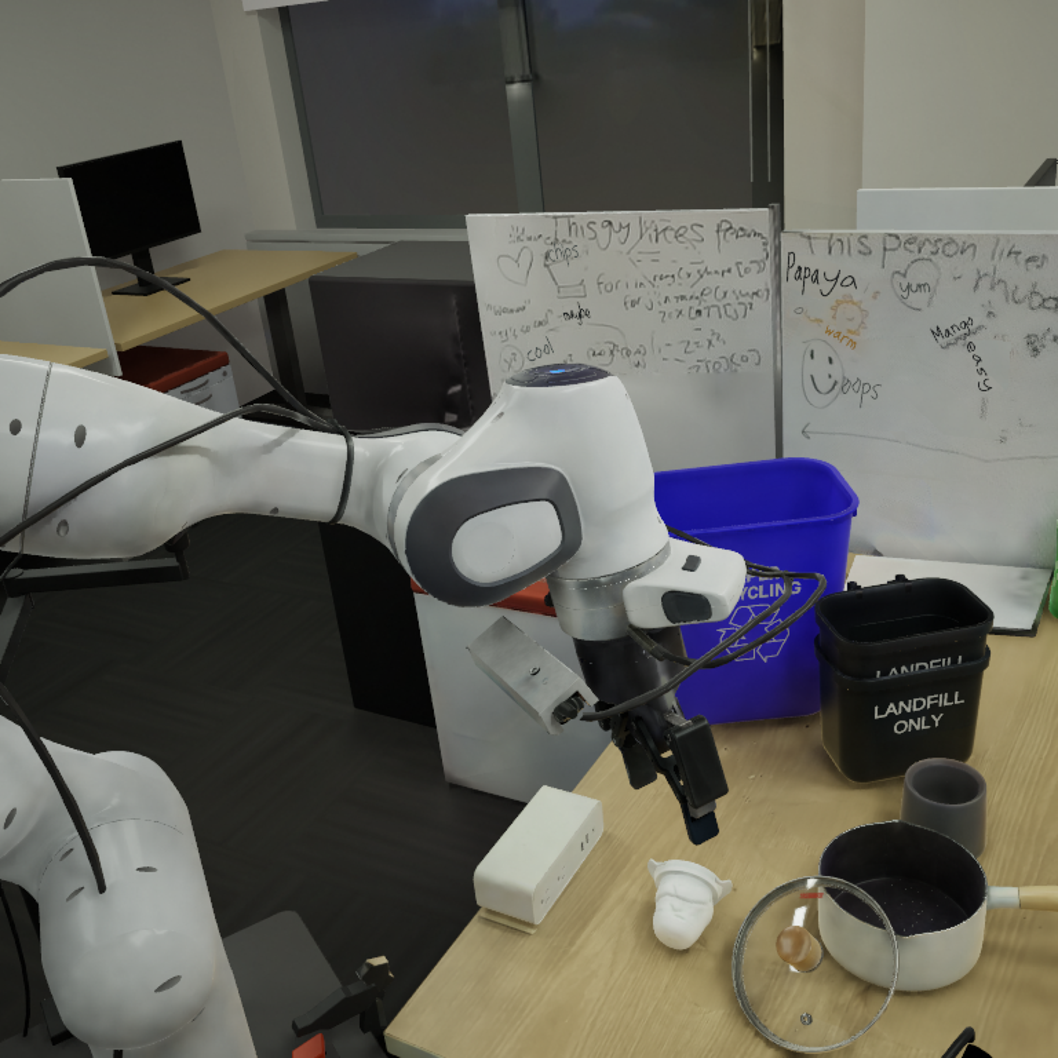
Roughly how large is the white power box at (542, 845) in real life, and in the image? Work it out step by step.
True size ≈ 17.1 cm
Opposite edges: (496, 911), (579, 795)
Size in pixels = √((579 - 496)² + (911 - 795)²) = 143 px
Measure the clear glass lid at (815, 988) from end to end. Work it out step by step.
True size ≈ 16.6 cm
Opposite edges: (815, 876), (815, 1053)
Size in pixels = 1053 - 876 = 177 px
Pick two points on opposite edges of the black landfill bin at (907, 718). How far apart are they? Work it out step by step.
True size ≈ 18.4 cm
Opposite edges: (819, 707), (978, 717)
Size in pixels = √((978 - 819)² + (717 - 707)²) = 159 px
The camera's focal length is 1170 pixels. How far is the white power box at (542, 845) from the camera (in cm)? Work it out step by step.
Distance = focal length · true size / size in pixels = 1170 · 17.1 / 143 = 139.9 cm
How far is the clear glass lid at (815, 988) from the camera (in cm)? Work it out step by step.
Distance = focal length · true size / size in pixels = 1170 · 16.6 / 177 = 109.7 cm
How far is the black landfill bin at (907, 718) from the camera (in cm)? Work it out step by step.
Distance = focal length · true size / size in pixels = 1170 · 18.4 / 159 = 135.4 cm
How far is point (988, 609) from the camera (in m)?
1.370
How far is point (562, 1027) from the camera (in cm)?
115.1
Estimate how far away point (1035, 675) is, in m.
1.610
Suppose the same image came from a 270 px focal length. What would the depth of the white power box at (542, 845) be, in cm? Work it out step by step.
Distance = focal length · true size / size in pixels = 270 · 17.1 / 143 = 32.3 cm
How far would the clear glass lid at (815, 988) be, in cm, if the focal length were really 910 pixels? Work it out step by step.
Distance = focal length · true size / size in pixels = 910 · 16.6 / 177 = 85.3 cm
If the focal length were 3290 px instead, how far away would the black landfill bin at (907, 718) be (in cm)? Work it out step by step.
Distance = focal length · true size / size in pixels = 3290 · 18.4 / 159 = 380.7 cm
